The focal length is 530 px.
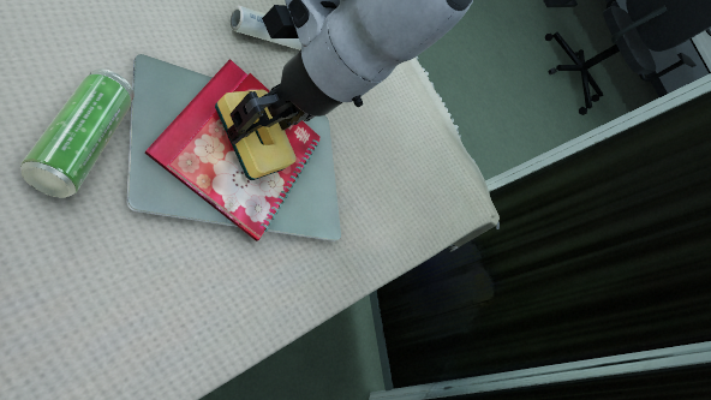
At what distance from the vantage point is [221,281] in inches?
25.21

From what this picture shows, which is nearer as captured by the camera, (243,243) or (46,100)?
(46,100)

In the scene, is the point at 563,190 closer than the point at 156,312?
No

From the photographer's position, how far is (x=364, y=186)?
2.855 feet

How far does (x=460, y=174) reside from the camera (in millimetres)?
1071

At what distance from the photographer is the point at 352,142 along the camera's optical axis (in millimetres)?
892

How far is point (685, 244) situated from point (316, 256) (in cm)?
75.4

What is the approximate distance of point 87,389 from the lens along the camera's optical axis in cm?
50.7

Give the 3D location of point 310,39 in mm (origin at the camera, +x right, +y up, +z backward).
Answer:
(-46, 166, -543)

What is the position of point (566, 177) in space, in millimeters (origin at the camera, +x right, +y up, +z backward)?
(492, 53, -1242)

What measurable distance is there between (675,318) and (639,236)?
17.3 cm

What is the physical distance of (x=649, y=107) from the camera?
1.12 meters

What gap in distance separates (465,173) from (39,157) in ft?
2.57

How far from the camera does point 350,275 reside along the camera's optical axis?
778mm

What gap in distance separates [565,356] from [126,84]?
1.06m

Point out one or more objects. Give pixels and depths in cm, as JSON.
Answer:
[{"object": "gray laptop", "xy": [160, 85], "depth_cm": 66.7}, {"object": "green drink can", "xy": [72, 142], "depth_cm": 52.5}]

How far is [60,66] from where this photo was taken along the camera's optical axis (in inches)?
23.91

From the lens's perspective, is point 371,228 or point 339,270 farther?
point 371,228
